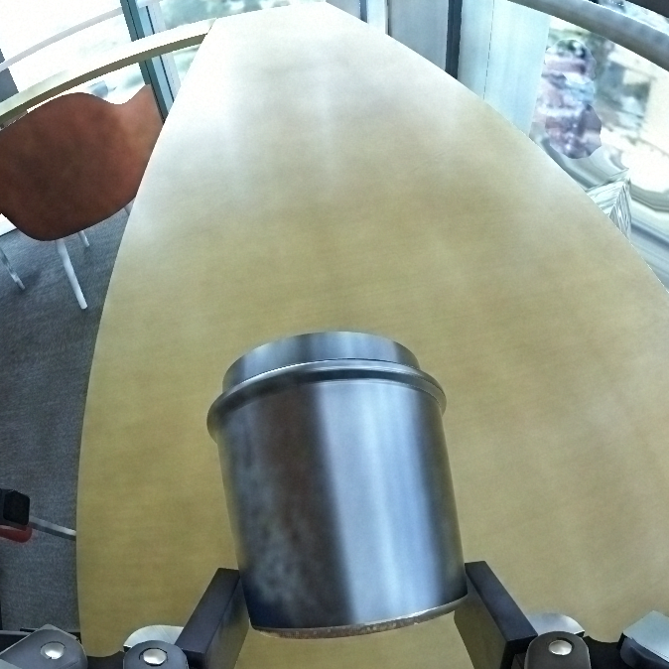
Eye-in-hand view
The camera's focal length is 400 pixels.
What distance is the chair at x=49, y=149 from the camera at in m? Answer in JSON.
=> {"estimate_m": 0.747}
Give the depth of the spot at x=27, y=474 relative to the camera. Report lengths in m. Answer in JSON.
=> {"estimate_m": 0.928}
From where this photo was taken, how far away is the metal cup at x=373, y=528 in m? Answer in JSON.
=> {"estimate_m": 0.075}
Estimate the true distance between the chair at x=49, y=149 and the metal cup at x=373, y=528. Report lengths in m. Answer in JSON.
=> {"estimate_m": 1.119}
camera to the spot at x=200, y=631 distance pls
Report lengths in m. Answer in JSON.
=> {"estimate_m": 0.061}
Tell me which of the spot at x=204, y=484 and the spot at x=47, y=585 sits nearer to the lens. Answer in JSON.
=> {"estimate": "spot at x=204, y=484"}
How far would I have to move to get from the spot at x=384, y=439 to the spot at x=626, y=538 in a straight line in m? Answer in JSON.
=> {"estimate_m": 0.186}
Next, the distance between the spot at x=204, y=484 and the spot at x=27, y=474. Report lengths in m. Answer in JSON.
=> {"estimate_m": 1.210}
